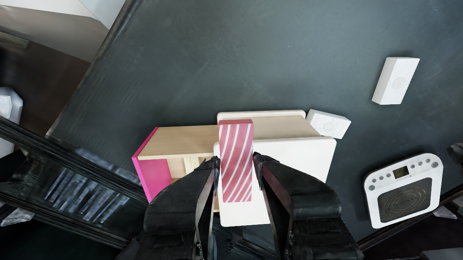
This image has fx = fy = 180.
Find the gripper displacement, left-right and up-down in the camera view, that aligns it with the white toy stove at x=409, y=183.
right 36.6 centimeters; down 18.2 centimeters
What's the distance to the white toy stove from the camera position?
38.3 centimeters
